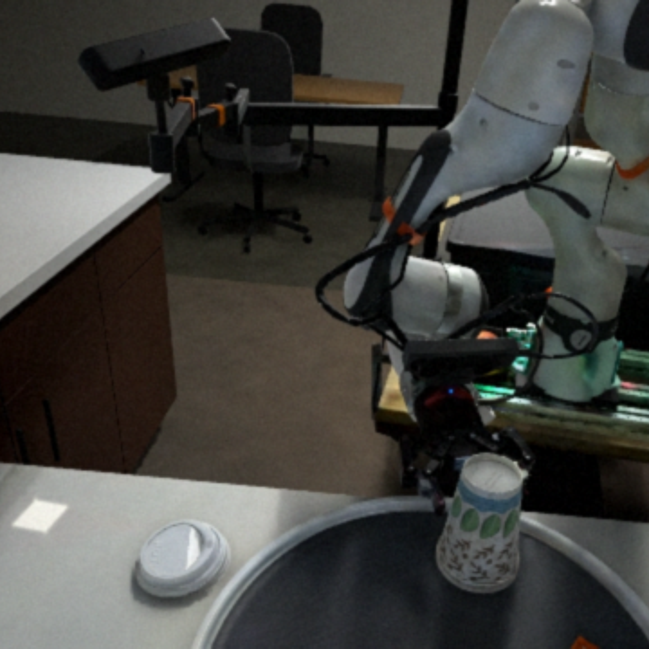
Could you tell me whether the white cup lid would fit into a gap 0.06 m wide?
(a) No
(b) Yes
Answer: a
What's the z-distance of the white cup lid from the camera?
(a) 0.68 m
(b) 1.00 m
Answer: a
